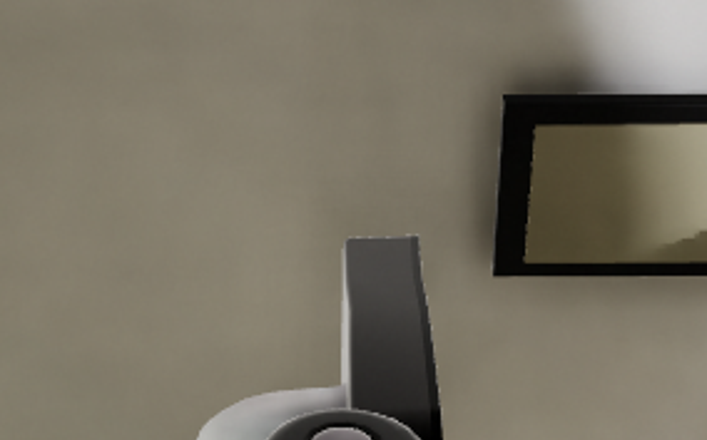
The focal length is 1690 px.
Could you estimate how far point (163, 36) is from the camera? Measure in cm.
17.7 centimeters

Okay, point (407, 436) versus the memory card near (618, 220): which one's closer to the camera?
point (407, 436)

how far away is point (105, 244) from the camera in this shot
Measure in cm.
19.5 centimeters

How far is the memory card near (618, 220) to point (163, 36)? Measure in cm.
5.4 centimeters

how far away is point (138, 210) from point (628, 297)
Measure in cm.
5.8 centimeters

Need depth of point (56, 118) from the camera. Measure in cm.
18.4 centimeters

Point (138, 210): less than 30 centimeters from camera? Write 1 for yes and 0 for no.
1

